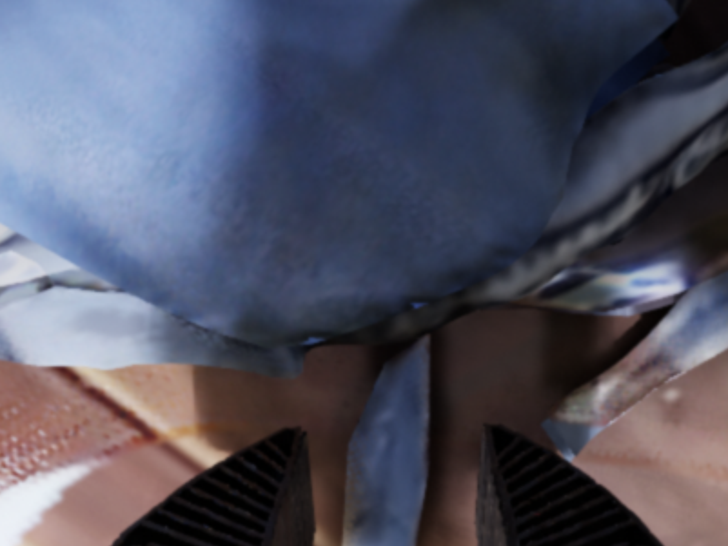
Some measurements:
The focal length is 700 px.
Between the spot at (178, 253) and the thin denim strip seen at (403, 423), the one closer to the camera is the spot at (178, 253).
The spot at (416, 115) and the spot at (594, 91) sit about 2.3 cm from each other.
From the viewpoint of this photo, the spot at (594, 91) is 9.0 cm away.
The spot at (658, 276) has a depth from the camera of 14.7 cm.
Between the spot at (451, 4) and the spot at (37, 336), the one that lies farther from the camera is the spot at (37, 336).
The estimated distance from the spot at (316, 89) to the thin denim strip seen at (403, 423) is 8.7 cm.
